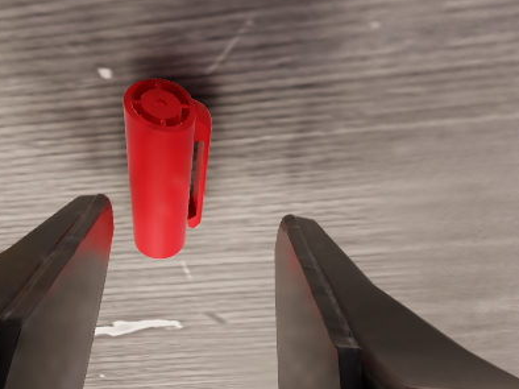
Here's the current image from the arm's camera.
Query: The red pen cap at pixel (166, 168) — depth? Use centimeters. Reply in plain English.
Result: From where the picture was taken, the red pen cap at pixel (166, 168) is about 14.1 centimeters away.
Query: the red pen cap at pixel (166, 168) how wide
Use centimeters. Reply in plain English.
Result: The red pen cap at pixel (166, 168) measures 1.4 centimeters across.
